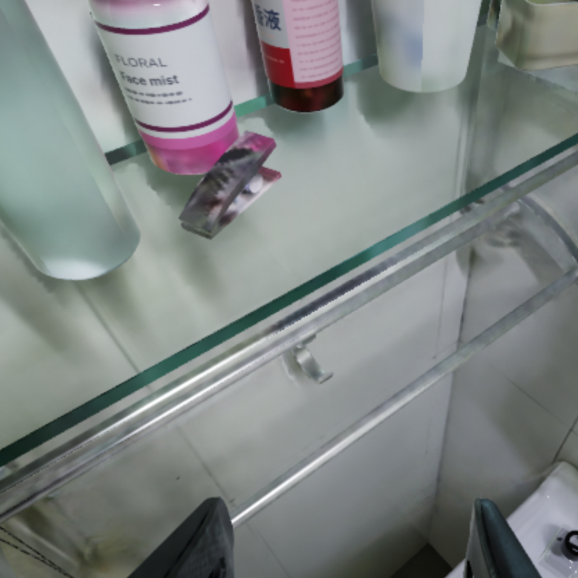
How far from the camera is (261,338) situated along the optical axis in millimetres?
222

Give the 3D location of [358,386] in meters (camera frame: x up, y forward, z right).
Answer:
(-0.118, 0.559, 0.086)

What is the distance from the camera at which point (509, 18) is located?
11.69 inches

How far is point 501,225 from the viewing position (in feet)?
1.589

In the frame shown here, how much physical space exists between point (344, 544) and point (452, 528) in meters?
0.343

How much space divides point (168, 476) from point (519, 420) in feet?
1.417

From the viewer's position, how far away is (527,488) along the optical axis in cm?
66.0

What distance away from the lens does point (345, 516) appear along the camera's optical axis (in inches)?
29.93

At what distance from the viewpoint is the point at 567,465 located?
0.545 meters

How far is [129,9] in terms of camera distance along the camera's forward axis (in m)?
0.214

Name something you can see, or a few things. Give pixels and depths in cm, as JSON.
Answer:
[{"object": "small amber bottle", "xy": [284, 15], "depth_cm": 25.6}, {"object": "beige rectangular container", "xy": [549, 22], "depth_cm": 27.7}]

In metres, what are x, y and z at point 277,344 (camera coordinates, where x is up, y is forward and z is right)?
(-0.045, 0.356, -0.001)

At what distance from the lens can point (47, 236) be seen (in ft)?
0.655
